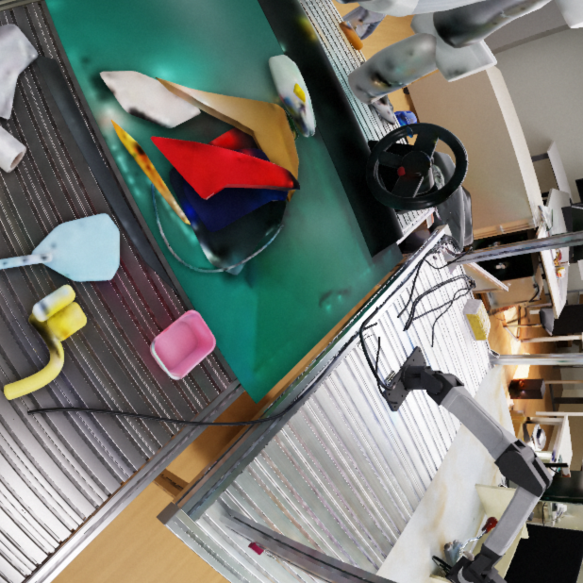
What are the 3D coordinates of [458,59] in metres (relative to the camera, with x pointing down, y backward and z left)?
(-0.592, -0.799, -0.398)

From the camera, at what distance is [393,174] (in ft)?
3.410

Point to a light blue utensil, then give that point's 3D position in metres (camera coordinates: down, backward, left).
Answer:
[94,244], at (-0.078, -0.556, 0.306)

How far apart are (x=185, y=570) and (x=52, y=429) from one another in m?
1.100

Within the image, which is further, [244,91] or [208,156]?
[244,91]

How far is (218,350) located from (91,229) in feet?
1.012

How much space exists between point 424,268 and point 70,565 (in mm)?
1512

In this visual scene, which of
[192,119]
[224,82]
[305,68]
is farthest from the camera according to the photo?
[305,68]

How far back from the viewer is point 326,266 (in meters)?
0.901

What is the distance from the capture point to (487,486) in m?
1.151

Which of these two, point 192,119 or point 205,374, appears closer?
point 205,374

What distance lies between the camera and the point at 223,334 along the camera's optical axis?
70.4 centimetres

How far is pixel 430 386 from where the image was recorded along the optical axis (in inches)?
34.08

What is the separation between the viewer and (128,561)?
1065 mm

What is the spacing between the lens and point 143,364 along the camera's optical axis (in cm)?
61.1

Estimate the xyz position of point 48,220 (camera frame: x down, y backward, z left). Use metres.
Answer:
(-0.121, -0.532, 0.383)

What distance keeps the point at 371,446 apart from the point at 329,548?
0.858 feet

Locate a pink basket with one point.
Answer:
(193, 345)

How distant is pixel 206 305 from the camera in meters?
0.691
